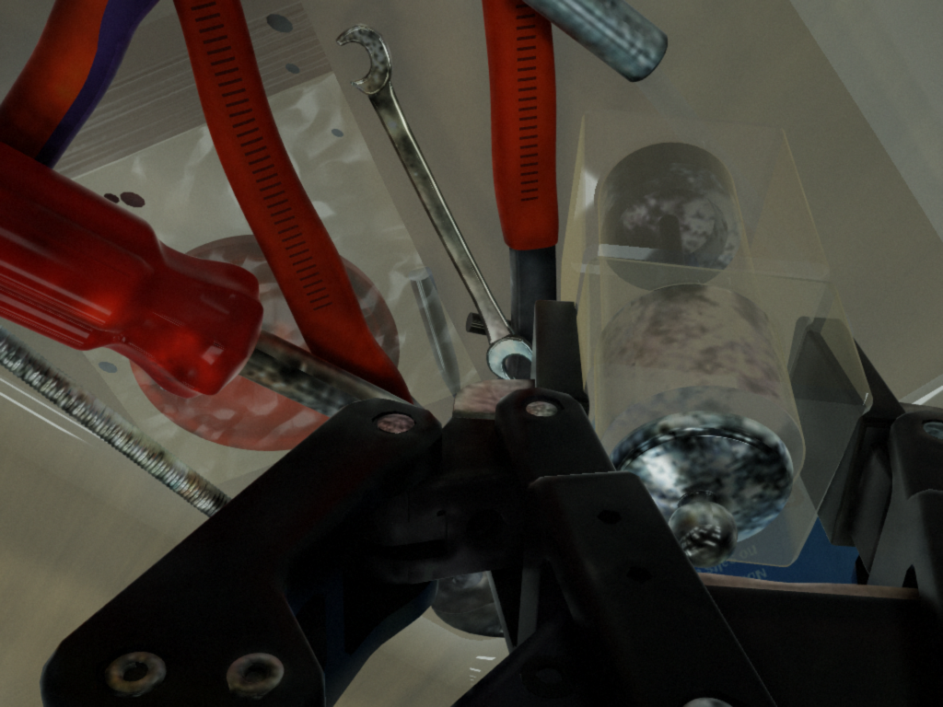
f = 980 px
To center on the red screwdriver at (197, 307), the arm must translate left.
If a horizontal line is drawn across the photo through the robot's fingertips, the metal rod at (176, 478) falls below it.
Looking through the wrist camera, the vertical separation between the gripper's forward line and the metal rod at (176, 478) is 0.06 metres down.
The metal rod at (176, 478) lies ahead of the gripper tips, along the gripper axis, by 0.04 metres.
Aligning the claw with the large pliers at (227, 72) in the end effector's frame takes 0.08 metres left and 0.05 metres up.
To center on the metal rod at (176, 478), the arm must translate left.
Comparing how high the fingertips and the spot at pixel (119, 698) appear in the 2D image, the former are higher.
